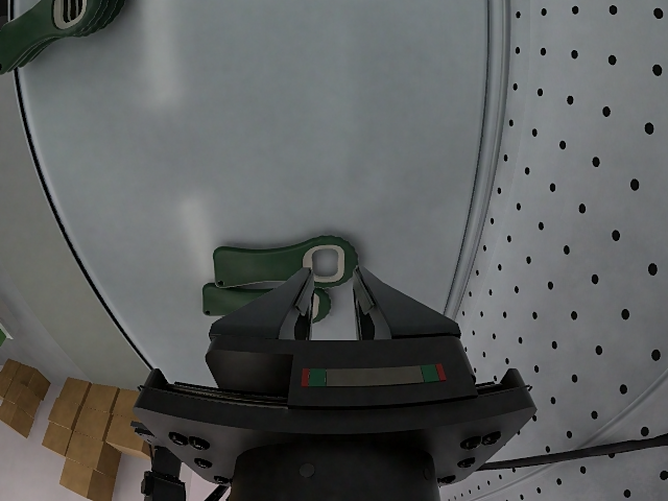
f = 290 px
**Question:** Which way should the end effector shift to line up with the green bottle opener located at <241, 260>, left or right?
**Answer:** left

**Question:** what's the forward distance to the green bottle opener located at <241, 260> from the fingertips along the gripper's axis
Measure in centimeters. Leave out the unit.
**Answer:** 4.1

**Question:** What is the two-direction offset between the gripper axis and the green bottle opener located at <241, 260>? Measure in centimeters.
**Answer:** 6.5 to the left, 1.3 down

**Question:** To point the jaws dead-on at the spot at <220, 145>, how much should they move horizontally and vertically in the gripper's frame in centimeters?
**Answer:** 6.7 to the left, 6.7 up

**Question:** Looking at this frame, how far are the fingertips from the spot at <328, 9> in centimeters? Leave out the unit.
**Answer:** 14.7

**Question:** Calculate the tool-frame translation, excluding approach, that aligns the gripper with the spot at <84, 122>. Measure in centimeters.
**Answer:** 16.8 to the left, 10.0 up

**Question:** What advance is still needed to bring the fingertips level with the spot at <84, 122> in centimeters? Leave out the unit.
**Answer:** 3.0

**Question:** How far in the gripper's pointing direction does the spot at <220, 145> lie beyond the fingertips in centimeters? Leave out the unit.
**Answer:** 4.0

